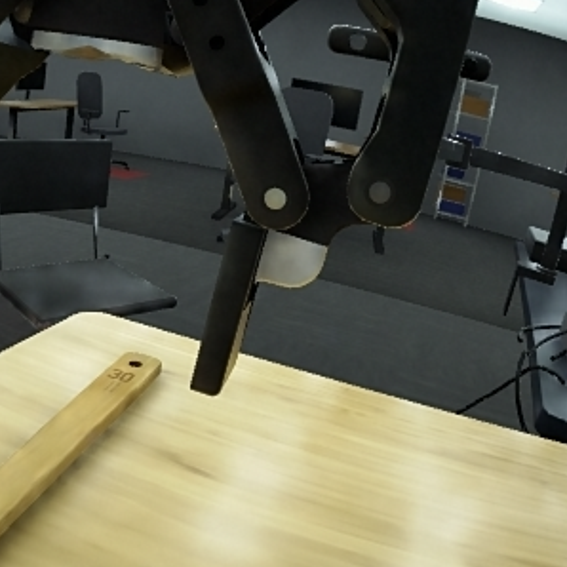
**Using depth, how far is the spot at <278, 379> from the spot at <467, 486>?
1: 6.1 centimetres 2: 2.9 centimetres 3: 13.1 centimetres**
3

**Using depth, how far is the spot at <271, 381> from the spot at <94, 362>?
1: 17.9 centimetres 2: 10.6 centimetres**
2

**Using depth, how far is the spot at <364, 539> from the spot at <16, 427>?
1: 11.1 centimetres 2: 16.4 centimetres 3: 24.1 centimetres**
2

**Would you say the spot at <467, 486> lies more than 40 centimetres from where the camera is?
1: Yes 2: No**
2

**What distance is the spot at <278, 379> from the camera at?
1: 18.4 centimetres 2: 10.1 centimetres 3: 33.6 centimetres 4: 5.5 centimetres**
3

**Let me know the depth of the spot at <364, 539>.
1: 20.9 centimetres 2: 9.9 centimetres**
1

